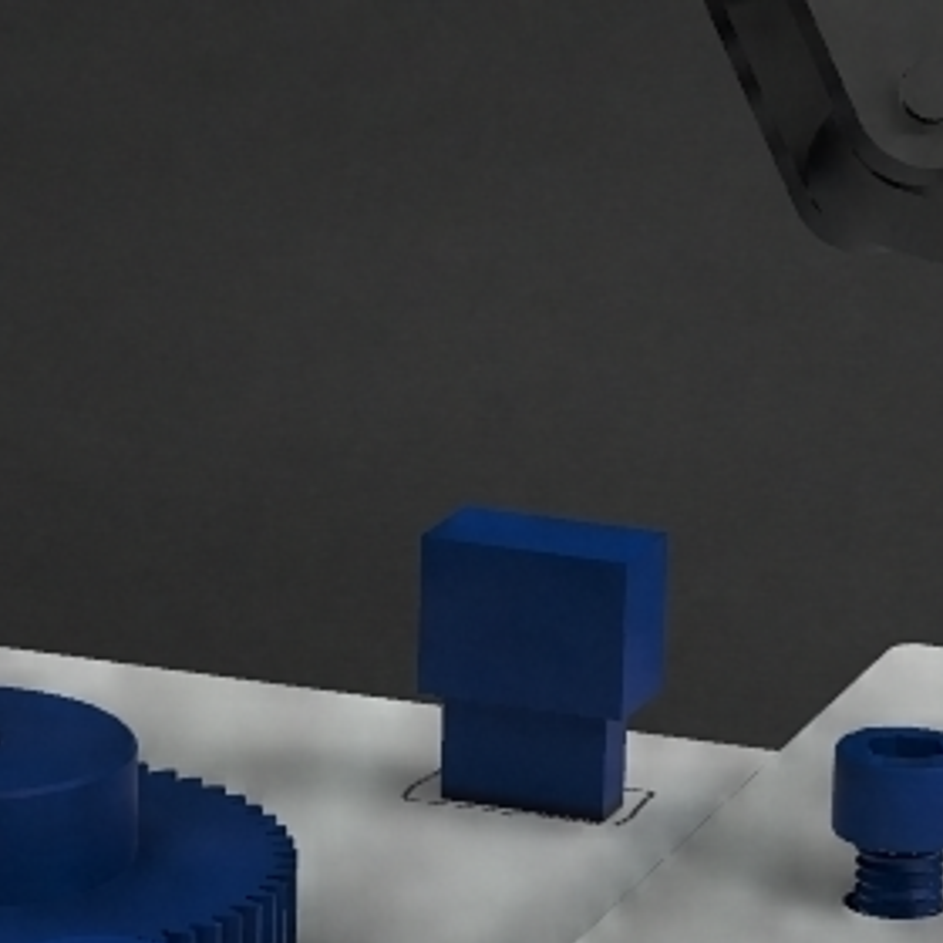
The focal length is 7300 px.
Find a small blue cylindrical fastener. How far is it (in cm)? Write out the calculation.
Position in the image: (887, 769)
Edges: (904, 727), (904, 919)
Apparent size = 919 - 727 = 192 px
True size ≈ 1.7 cm
Distance from the camera = focal length * true size / apparent size = 7300 * 1.7 / 192 = 64.6 cm
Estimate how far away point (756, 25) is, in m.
0.590
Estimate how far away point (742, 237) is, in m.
0.956
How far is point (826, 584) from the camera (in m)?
0.805
